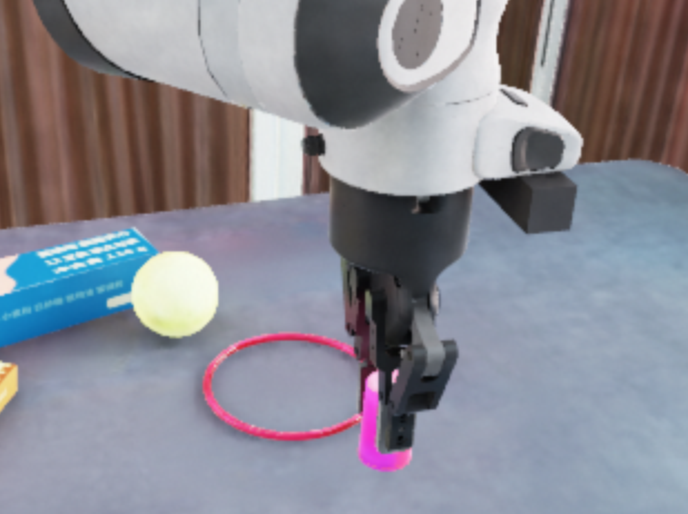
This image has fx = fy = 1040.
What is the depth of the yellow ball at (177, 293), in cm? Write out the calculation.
True span ≈ 6.5 cm
Edge pixels: (131, 293), (218, 293)
Span in pixels = 218 - 131 = 87 px
Depth = focal length · true span / span in pixels = 1040 · 6.5 / 87 = 77.7 cm
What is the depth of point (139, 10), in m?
0.407
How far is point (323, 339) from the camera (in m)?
0.824
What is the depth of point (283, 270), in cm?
92.2
